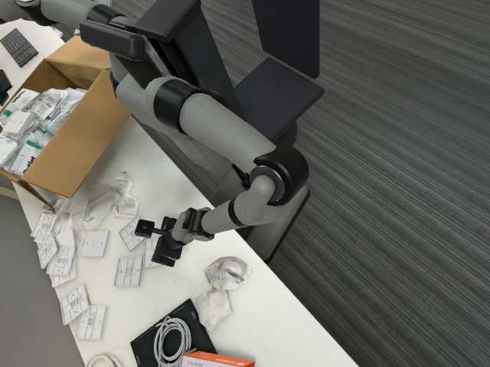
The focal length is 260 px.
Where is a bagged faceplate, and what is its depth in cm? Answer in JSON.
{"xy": [51, 99], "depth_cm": 99.0}
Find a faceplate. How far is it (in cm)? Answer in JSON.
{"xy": [46, 226], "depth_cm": 96.9}
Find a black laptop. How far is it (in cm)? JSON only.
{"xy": [196, 328], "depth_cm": 69.7}
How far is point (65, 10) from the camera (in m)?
0.626
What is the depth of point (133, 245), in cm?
86.2
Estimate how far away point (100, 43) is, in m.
0.506
